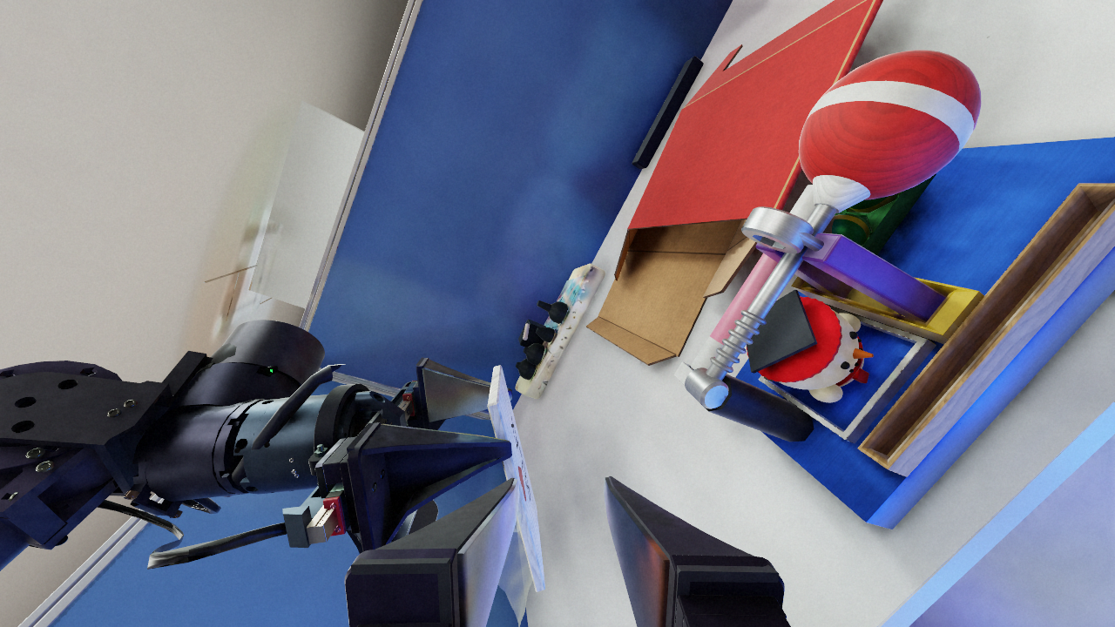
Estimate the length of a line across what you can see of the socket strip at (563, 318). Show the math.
Real size ~ 27.6 cm
Endpoints: (523, 395), (593, 264)
Size in pixels = sqrt((593 - 523)**2 + (395 - 264)**2) = 149 px
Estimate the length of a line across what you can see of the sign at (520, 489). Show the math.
Real size ~ 13.8 cm
Endpoints: (492, 376), (545, 589)
Size in pixels = sqrt((545 - 492)**2 + (589 - 376)**2) = 219 px
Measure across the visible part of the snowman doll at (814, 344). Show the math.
Real size ~ 4.7 cm
Endpoints: (796, 388), (830, 307)
Size in pixels = sqrt((830 - 796)**2 + (388 - 307)**2) = 88 px
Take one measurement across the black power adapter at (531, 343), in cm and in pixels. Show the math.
Real size ~ 9.8 cm
Endpoints: (518, 371), (542, 324)
Size in pixels = sqrt((542 - 518)**2 + (371 - 324)**2) = 53 px
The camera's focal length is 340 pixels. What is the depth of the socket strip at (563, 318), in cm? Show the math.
Distance = focal length * real size / size in pixels = 340 * 27.6 / 149 = 63.0 cm
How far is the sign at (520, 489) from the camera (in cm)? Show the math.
Distance = focal length * real size / size in pixels = 340 * 13.8 / 219 = 21.4 cm
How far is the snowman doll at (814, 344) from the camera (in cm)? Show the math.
Distance = focal length * real size / size in pixels = 340 * 4.7 / 88 = 18.2 cm
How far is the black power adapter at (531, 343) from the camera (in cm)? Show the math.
Distance = focal length * real size / size in pixels = 340 * 9.8 / 53 = 62.9 cm
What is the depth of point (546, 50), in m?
0.539
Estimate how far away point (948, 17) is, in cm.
25.0
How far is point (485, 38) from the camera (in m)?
0.516
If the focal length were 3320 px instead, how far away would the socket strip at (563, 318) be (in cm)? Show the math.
Distance = focal length * real size / size in pixels = 3320 * 27.6 / 149 = 615.0 cm
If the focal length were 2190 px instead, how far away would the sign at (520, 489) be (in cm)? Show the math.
Distance = focal length * real size / size in pixels = 2190 * 13.8 / 219 = 138.0 cm
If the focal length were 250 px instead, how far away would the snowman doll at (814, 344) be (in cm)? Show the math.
Distance = focal length * real size / size in pixels = 250 * 4.7 / 88 = 13.4 cm
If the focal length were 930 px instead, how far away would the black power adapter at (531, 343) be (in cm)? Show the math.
Distance = focal length * real size / size in pixels = 930 * 9.8 / 53 = 172.0 cm
